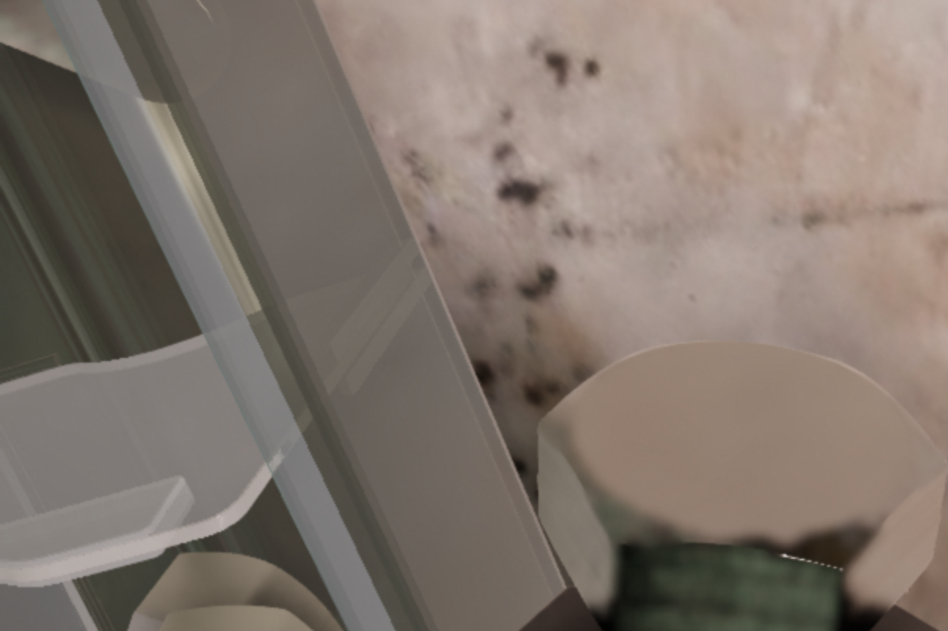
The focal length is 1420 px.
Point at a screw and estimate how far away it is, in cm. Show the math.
Pixel: (805, 457)
Opposite edges: (538, 495), (943, 495)
Size in pixels = 943 - 538 = 405 px
Real size ≈ 2.6 cm
Distance = focal length * real size / size in pixels = 1420 * 2.6 / 405 = 9.1 cm
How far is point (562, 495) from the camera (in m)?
0.092
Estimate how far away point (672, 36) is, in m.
0.151
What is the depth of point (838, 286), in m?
0.159
